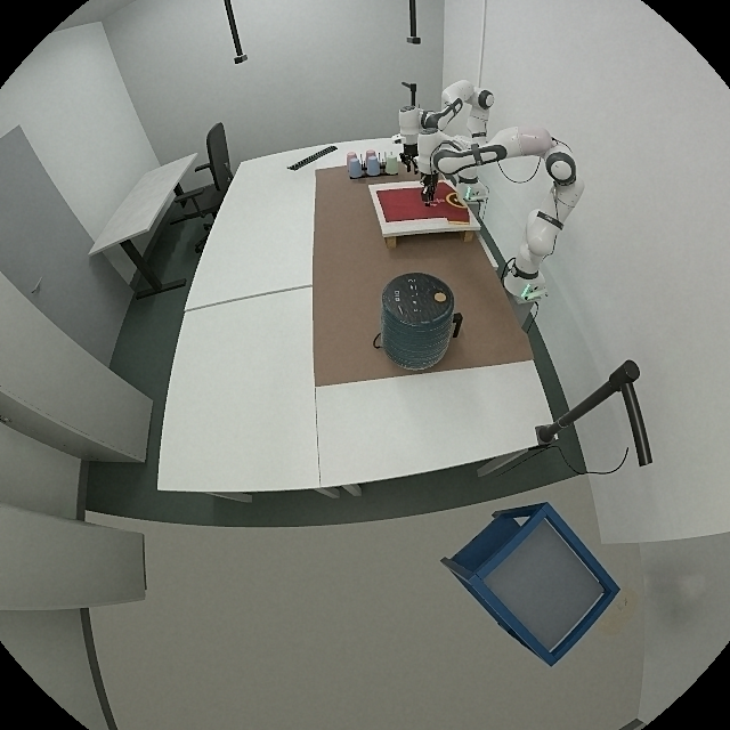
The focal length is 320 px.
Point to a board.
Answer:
(436, 227)

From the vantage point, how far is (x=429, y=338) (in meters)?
0.880

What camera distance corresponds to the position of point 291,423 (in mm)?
1007

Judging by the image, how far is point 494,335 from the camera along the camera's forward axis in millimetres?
1113

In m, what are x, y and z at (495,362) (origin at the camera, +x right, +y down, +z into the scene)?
(0.466, -0.010, 1.061)

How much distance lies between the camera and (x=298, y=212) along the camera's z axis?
1.564 meters

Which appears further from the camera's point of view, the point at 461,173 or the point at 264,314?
the point at 461,173

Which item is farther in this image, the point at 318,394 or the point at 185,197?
the point at 185,197

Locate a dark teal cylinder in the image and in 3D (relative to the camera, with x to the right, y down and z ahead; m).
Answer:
(426, 317), at (0.166, -0.129, 0.843)

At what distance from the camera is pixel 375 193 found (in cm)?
143.4

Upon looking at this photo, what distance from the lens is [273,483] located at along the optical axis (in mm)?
915

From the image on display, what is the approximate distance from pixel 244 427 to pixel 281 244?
907 mm

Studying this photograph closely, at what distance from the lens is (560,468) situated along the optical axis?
5.028ft

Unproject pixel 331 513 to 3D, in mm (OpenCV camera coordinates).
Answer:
(-178, 786, 1534)

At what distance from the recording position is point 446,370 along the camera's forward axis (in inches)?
41.75

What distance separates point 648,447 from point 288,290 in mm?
1329

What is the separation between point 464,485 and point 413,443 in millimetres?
823

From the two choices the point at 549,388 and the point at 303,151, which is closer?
the point at 549,388

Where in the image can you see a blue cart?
(516,561)

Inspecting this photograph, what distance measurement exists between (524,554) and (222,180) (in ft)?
10.253
